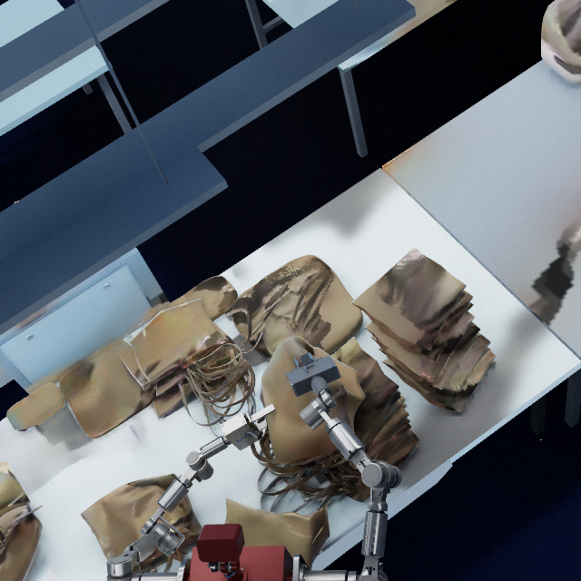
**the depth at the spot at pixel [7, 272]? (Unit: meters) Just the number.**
2.01

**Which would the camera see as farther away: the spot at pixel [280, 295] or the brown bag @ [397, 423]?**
spot at pixel [280, 295]

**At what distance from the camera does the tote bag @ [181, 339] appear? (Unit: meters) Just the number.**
3.63

